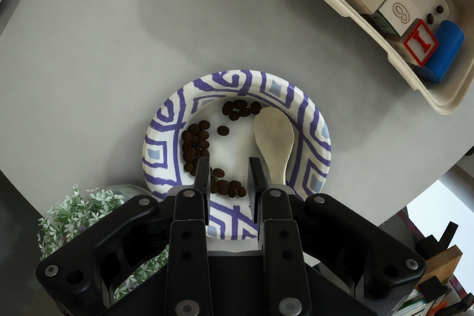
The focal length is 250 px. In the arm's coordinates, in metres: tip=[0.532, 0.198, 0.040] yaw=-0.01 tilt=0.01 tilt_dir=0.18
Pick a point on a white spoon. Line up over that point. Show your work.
White spoon: pixel (274, 136)
Going straight down, the gripper lands at: (227, 133)
Gap right in the image ≈ 0.040 m
Gap up in the image ≈ -0.003 m
Image right, in the arm's axes = (cos(yaw), sin(yaw)) = (cos(-0.01), sin(-0.01)) = (1.000, -0.010)
Image up, in the arm's axes = (-sin(yaw), cos(yaw)) = (0.010, 1.000)
Move = gap right * image right + gap up * image up = 0.040 * (1.000, -0.010) + (-0.003) * (0.010, 1.000) = (0.040, -0.003) m
Target = tip + move = (0.532, 0.198) + (0.040, -0.003) = (0.572, 0.195) m
Length of the move = sqrt(0.040^2 + (-0.003)^2) = 0.040 m
Lined up before the move (within 0.02 m)? 0.040 >= 0.02, so no
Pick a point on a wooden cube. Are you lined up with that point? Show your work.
Wooden cube: pixel (401, 12)
Going straight down, the gripper lands at: (227, 133)
Gap right in the image ≈ 0.134 m
Gap up in the image ≈ 0.112 m
Image right, in the arm's axes = (cos(yaw), sin(yaw)) = (cos(-0.01), sin(-0.01)) = (1.000, -0.010)
Image up, in the arm's axes = (-sin(yaw), cos(yaw)) = (0.010, 1.000)
Move = gap right * image right + gap up * image up = 0.134 * (1.000, -0.010) + 0.112 * (0.010, 1.000) = (0.135, 0.111) m
Target = tip + move = (0.532, 0.198) + (0.135, 0.111) = (0.667, 0.309) m
Length of the move = sqrt(0.135^2 + 0.111^2) = 0.175 m
Lined up (within 0.02 m)? 0.175 >= 0.02, so no
